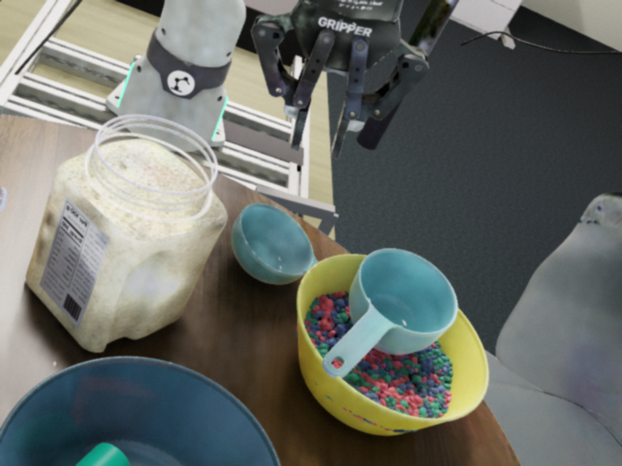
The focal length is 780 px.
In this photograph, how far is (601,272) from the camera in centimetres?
197.1

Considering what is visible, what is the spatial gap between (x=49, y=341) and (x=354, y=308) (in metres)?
0.24

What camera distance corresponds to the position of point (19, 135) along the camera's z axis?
0.74 meters

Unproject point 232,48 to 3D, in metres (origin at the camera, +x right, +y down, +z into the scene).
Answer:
(-0.111, -0.260, 1.103)

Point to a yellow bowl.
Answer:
[466,374]

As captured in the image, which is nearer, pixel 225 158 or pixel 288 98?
pixel 288 98

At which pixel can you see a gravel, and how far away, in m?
(335, 309), 0.687 m

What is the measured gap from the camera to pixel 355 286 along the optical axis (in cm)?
64.6

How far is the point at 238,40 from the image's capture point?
1.58 m

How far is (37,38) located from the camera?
1.26m

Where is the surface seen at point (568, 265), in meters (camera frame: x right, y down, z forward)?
(0.646, 0.082, 1.972)

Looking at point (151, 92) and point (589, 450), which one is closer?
point (151, 92)

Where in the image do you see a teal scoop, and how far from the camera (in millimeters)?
(413, 298), 704 millimeters

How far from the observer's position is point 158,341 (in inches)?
24.51

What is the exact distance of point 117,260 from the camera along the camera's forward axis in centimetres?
52.8

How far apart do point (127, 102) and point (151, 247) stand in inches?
26.54

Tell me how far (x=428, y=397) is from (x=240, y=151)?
68.9 centimetres

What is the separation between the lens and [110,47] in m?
1.40

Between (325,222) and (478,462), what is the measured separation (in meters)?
0.56

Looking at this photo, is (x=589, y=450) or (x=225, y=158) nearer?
(x=225, y=158)
